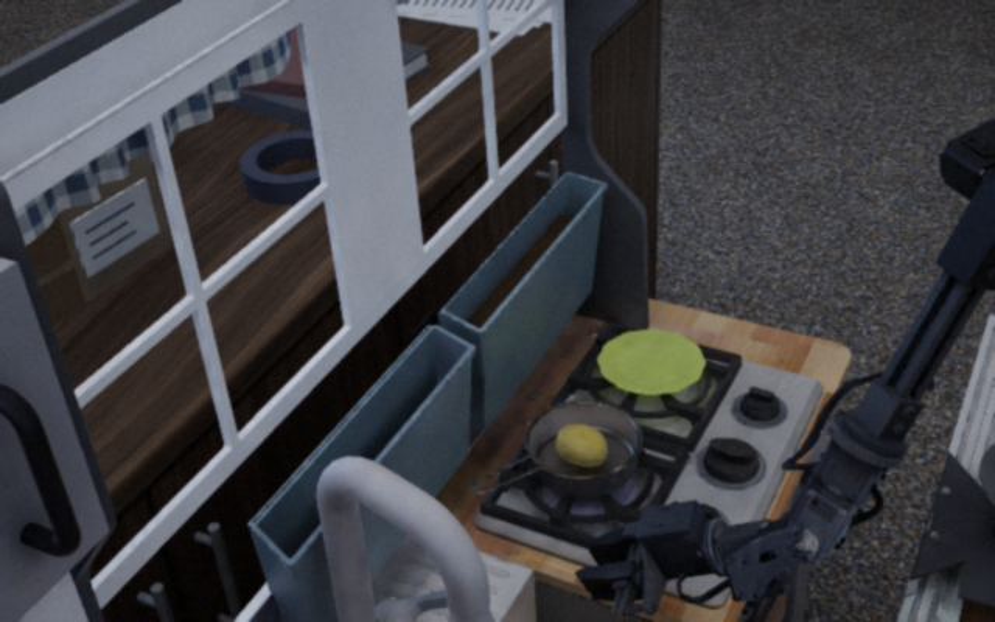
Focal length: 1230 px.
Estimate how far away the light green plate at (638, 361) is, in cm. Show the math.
Real size: about 9.7 cm
Edge pixels: (598, 363), (705, 363)
Size in the image = 705 - 598 = 107 px
Depth = focal length * real size / size in the image = 1230 * 9.7 / 107 = 111.5 cm
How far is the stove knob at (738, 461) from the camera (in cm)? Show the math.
Real size: about 4.8 cm
Edge pixels: (702, 461), (760, 461)
Size in the image = 760 - 702 = 58 px
Depth = focal length * real size / size in the image = 1230 * 4.8 / 58 = 101.8 cm
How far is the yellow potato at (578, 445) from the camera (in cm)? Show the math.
Real size: about 4.2 cm
Edge pixels: (555, 445), (605, 445)
Size in the image = 605 - 555 = 50 px
Depth = focal length * real size / size in the image = 1230 * 4.2 / 50 = 103.3 cm
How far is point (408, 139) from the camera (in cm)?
88.3
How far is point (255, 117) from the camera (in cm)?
134.7
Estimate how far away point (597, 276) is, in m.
1.223
